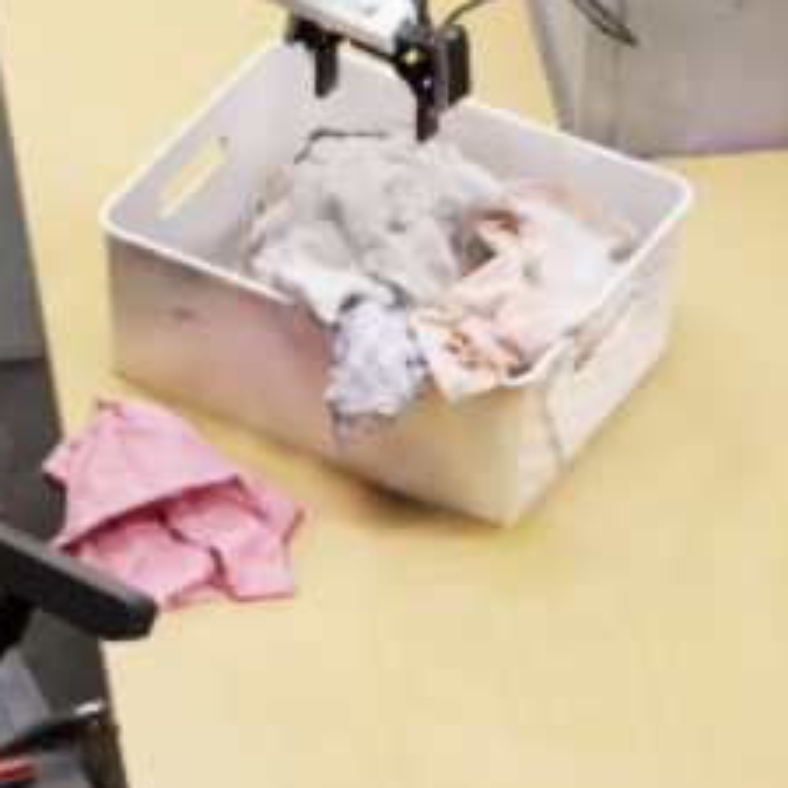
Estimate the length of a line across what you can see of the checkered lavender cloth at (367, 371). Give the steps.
Real size ≈ 9.0 cm
Opposite edges: (342, 315), (391, 423)
Size in pixels = √((391 - 342)² + (423 - 315)²) = 119 px
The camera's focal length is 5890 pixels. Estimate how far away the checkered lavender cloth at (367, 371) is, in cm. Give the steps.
Depth = focal length · real size / size in pixels = 5890 · 9.0 / 119 = 445.5 cm
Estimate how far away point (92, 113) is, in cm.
493.7
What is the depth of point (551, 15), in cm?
495.4
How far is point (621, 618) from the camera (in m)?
4.447
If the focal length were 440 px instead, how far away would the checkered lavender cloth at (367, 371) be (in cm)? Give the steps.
Depth = focal length · real size / size in pixels = 440 · 9.0 / 119 = 33.3 cm
